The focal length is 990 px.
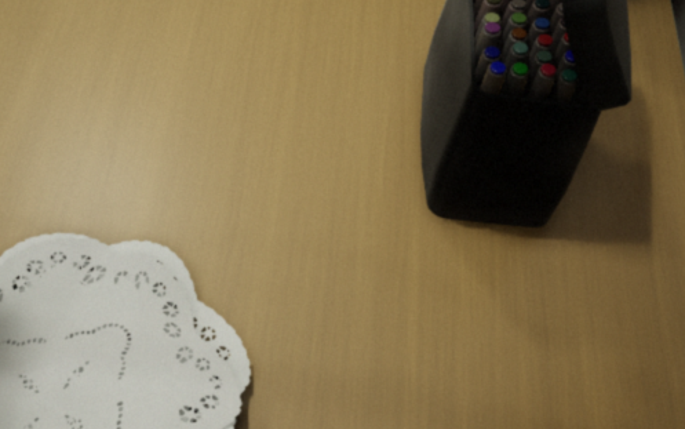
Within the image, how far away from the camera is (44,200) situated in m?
0.795

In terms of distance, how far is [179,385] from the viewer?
0.697m

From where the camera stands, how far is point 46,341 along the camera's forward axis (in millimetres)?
713

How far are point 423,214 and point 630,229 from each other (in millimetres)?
178

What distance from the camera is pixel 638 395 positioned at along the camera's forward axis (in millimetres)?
745

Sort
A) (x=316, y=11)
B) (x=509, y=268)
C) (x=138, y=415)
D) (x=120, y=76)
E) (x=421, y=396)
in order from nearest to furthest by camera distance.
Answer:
(x=138, y=415) < (x=421, y=396) < (x=509, y=268) < (x=120, y=76) < (x=316, y=11)

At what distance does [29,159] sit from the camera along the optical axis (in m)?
0.818

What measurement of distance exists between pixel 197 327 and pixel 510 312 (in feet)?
0.801

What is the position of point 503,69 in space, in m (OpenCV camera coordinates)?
(0.114, -0.102, 0.698)

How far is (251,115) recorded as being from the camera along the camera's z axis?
87.1cm

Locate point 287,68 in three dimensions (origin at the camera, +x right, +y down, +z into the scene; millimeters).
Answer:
(-51, -135, 910)

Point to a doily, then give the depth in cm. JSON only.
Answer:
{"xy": [172, 261], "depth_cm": 75.9}

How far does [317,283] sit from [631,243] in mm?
270

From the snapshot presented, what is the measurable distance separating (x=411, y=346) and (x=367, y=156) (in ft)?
0.615

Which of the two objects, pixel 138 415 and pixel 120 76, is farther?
pixel 120 76

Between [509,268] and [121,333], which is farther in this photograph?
[509,268]

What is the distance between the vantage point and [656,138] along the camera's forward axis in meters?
0.905

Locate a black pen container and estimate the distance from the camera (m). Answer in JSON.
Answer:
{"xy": [546, 95], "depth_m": 0.717}

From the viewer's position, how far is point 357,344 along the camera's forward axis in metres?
0.747
